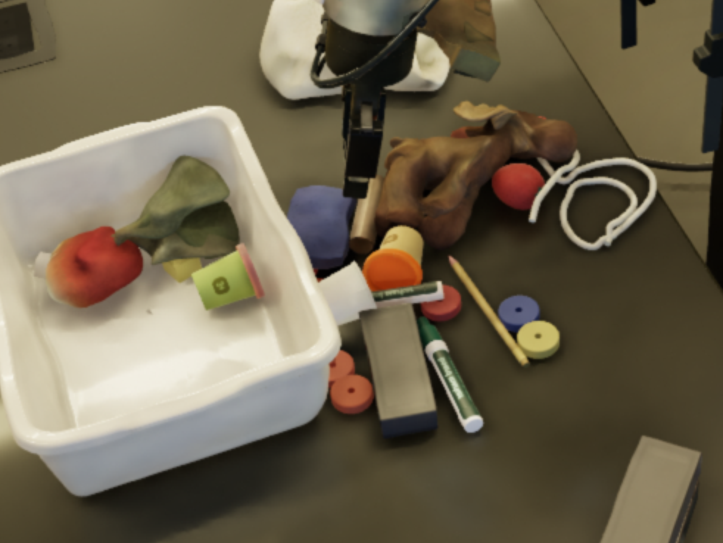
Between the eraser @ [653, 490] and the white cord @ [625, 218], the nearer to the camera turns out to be the eraser.
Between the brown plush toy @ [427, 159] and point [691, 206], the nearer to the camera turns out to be the brown plush toy @ [427, 159].
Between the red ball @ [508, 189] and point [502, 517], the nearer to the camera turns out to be point [502, 517].
